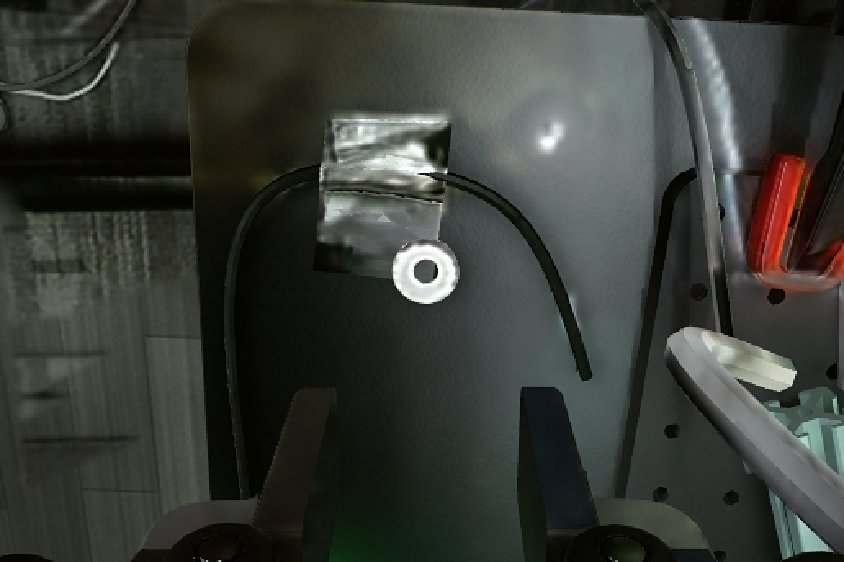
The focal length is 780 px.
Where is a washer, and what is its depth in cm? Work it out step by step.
Position in the image: (437, 286)
Opposite edges: (392, 271), (459, 271)
Size in pixels = 459 - 392 = 67 px
Physical size ≈ 2.2 cm
Depth = focal length * physical size / size in pixels = 780 * 2.2 / 67 = 25.6 cm
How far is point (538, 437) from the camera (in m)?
0.107
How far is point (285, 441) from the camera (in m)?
0.106
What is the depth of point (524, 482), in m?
0.118
